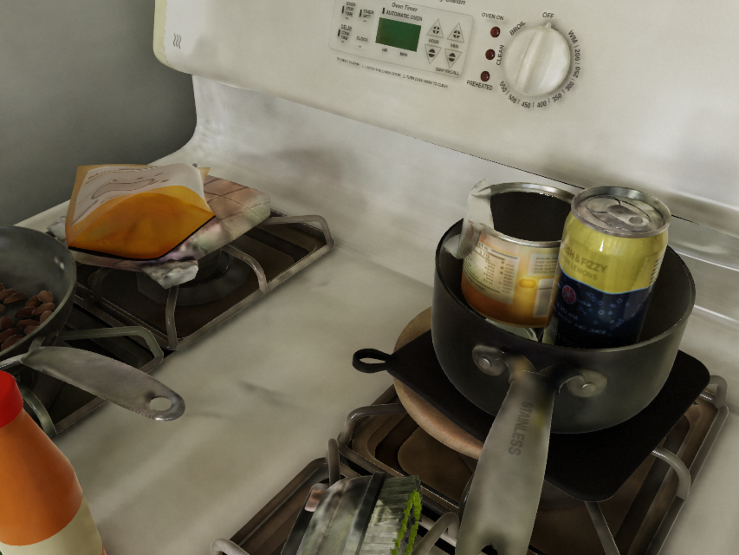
Under 100 centimeters from the camera, the grate near (294,270)?
Options: No | Yes
Yes
Is the sauce bottle near (50,513) farther from the camera than the oven knob near (538,53), or is it the other way around?
Options: the oven knob | the sauce bottle
the oven knob
depth from camera for the yellow-blue soda can near (625,226)
Options: 38 centimeters | 63 centimeters
38 centimeters
Find the depth of the surface at (243,77).
Options: 110 centimeters | 74 centimeters | 50 centimeters
74 centimeters
